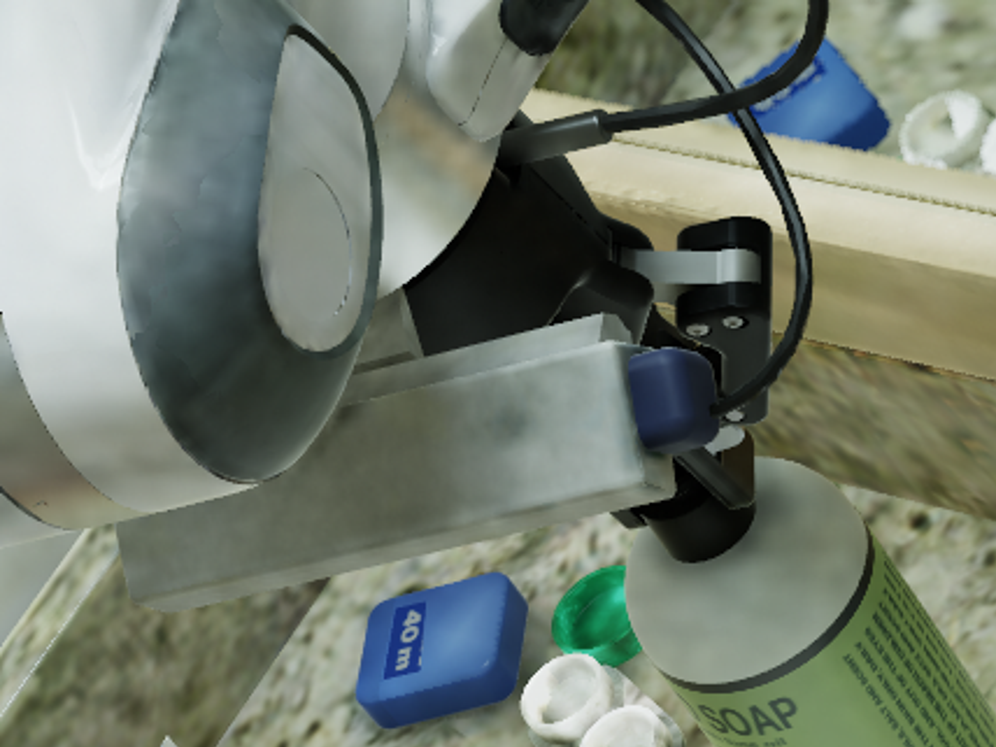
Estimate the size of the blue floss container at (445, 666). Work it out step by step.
Actual size ≈ 5.3 cm
Edges: (358, 671), (525, 629)
Apparent size = √((525 − 358)² + (671 − 629)²) = 172 px
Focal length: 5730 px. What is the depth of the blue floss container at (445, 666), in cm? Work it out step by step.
Depth = focal length × actual size / apparent size = 5730 × 5.3 / 172 = 176.6 cm
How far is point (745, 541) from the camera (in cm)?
148.8
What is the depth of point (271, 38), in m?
1.211
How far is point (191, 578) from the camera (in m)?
1.327
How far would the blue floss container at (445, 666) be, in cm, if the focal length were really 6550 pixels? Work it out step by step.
Depth = focal length × actual size / apparent size = 6550 × 5.3 / 172 = 201.8 cm
